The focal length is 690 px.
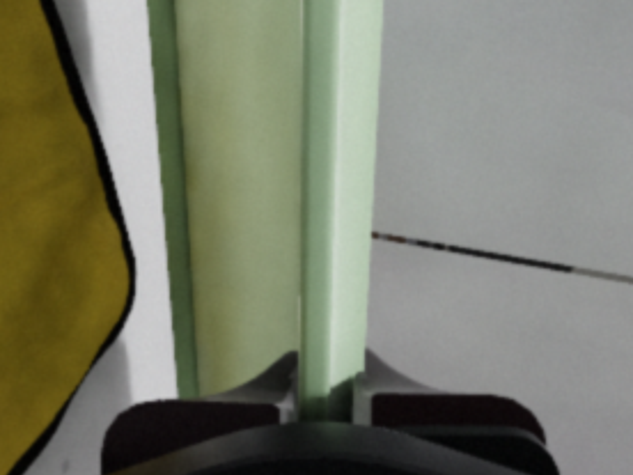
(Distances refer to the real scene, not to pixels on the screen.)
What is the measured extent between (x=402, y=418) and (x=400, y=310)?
0.59 meters

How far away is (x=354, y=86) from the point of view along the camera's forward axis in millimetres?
103

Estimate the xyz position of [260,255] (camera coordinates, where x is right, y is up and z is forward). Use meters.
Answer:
(-0.016, -0.005, 0.204)

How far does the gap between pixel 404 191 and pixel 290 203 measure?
40.7cm

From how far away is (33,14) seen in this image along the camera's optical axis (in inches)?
12.03

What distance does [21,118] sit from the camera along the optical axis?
0.31 meters

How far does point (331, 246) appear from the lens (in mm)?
108

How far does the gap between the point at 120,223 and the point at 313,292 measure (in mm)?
302

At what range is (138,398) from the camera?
0.48 meters

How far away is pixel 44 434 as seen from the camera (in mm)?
377

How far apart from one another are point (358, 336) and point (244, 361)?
0.13 m

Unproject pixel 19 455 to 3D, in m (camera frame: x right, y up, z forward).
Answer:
(-0.148, -0.107, 0.362)

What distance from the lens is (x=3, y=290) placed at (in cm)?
32.0

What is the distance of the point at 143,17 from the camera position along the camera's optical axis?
1.308 feet

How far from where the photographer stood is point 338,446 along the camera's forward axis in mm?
71

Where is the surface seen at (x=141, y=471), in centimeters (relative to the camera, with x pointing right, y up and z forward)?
(-1.8, -2.4, 7.5)

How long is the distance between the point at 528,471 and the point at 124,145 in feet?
1.18

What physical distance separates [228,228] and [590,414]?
1.846 ft
